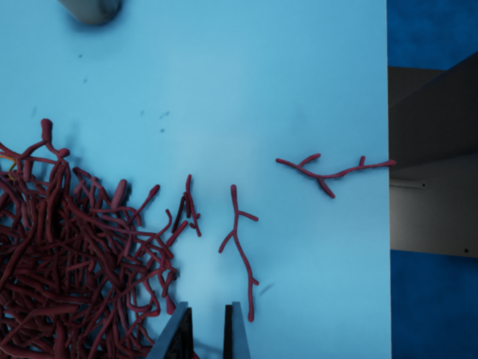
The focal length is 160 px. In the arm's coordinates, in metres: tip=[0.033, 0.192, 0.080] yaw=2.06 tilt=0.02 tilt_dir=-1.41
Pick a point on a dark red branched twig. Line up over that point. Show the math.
Dark red branched twig: at (328, 191)
Spot straight below the gripper: (217, 282)
Gap right in the image ≈ 0.080 m
Gap up in the image ≈ 0.065 m
Image right, in the arm's axes = (cos(yaw), sin(yaw)) = (cos(2.06), sin(2.06)) = (-0.470, 0.883)
Image up, in the arm's axes = (-sin(yaw), cos(yaw)) = (-0.883, -0.470)
Move = gap right * image right + gap up * image up = 0.080 * (-0.470, 0.883) + 0.065 * (-0.883, -0.470) = (-0.095, 0.040) m
Target = tip + move = (0.033, 0.192) + (-0.095, 0.040) = (-0.062, 0.232) m
Distance to move = sqrt((-0.095)^2 + 0.040^2) = 0.103 m
Lined up before the move (within 0.02 m)? 0.103 >= 0.02, so no
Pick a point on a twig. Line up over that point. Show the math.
Twig: at (250, 317)
Spot straight below the gripper: (217, 282)
Gap right in the image ≈ 0.022 m
Gap up in the image ≈ -0.018 m
Image right, in the arm's axes = (cos(yaw), sin(yaw)) = (cos(2.06), sin(2.06)) = (-0.470, 0.883)
Image up, in the arm's axes = (-sin(yaw), cos(yaw)) = (-0.883, -0.470)
Move = gap right * image right + gap up * image up = 0.022 * (-0.470, 0.883) + (-0.018) * (-0.883, -0.470) = (0.006, 0.028) m
Target = tip + move = (0.033, 0.192) + (0.006, 0.028) = (0.039, 0.220) m
Distance to move = sqrt(0.006^2 + 0.028^2) = 0.029 m
Lined up before the move (within 0.02 m)? 0.029 >= 0.02, so no
